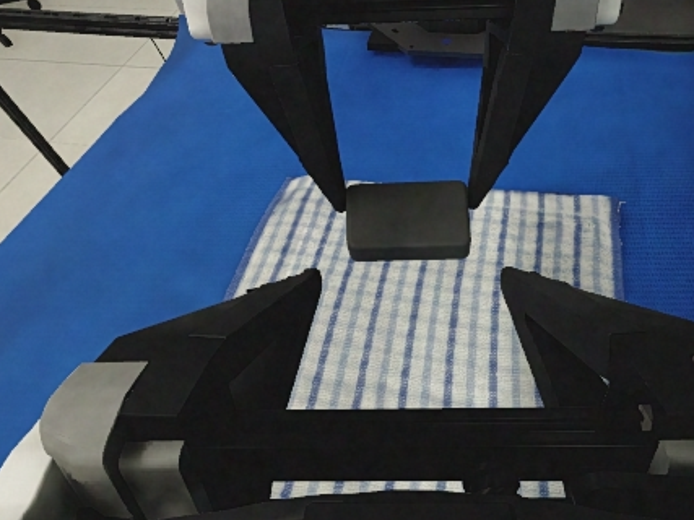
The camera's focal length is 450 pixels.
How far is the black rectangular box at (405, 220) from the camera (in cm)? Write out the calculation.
Actual span ≈ 5.3 cm
Edge pixels: (346, 222), (469, 219)
Apparent span = √((469 − 346)² + (222 − 219)²) = 123 px
Distance from the camera = focal length × actual span ÷ apparent span = 450 × 5.3 ÷ 123 = 19.4 cm
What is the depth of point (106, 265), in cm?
34.8
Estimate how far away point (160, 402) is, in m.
0.08
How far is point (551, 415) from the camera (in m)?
0.09
